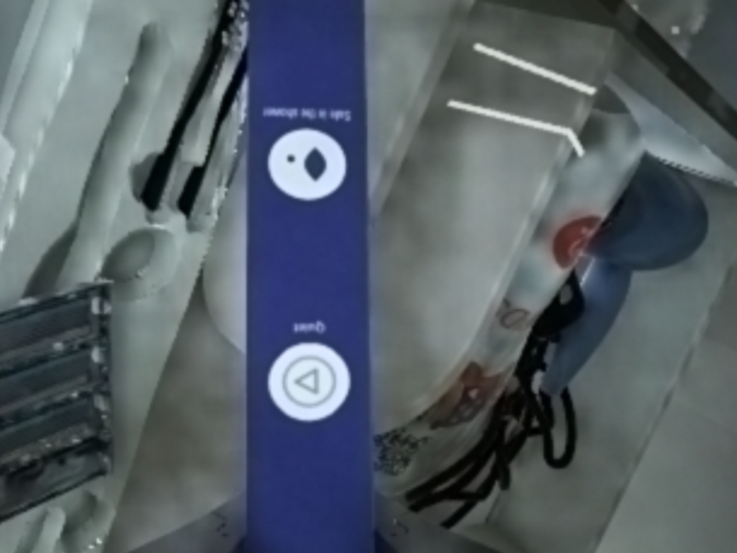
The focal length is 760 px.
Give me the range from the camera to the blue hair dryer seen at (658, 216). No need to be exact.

That's 0.47 m.

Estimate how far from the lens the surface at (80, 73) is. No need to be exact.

Estimated at 0.22 m.

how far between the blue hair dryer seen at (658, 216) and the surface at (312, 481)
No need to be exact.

Just about 0.38 m.

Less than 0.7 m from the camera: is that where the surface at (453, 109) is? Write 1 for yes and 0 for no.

1

